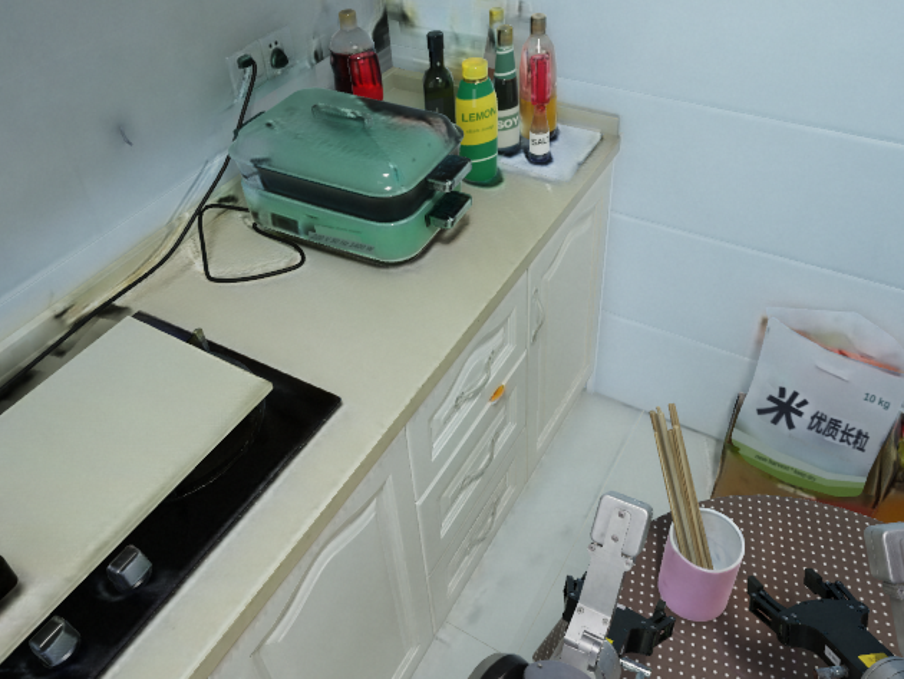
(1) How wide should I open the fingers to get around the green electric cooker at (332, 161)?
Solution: about 0.29 meters
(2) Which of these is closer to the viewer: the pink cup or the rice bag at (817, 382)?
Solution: the pink cup
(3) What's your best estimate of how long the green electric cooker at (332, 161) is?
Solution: about 0.44 meters
